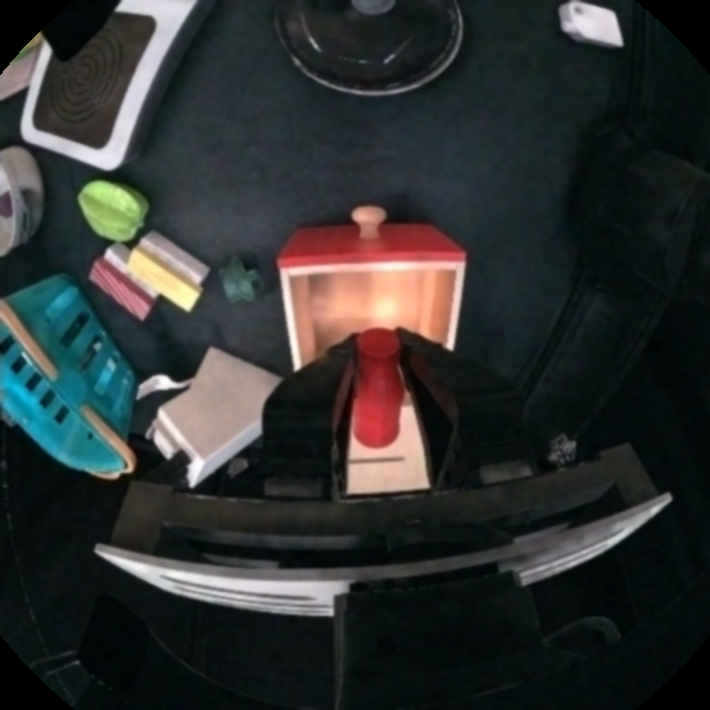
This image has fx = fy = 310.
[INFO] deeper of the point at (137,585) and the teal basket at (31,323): The point at (137,585)
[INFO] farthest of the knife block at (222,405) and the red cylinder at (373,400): The knife block
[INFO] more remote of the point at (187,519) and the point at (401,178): The point at (401,178)
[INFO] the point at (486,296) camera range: 28.9cm
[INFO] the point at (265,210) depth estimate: 23.0cm
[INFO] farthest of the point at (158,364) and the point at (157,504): The point at (158,364)
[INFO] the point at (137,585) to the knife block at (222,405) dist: 31.5cm
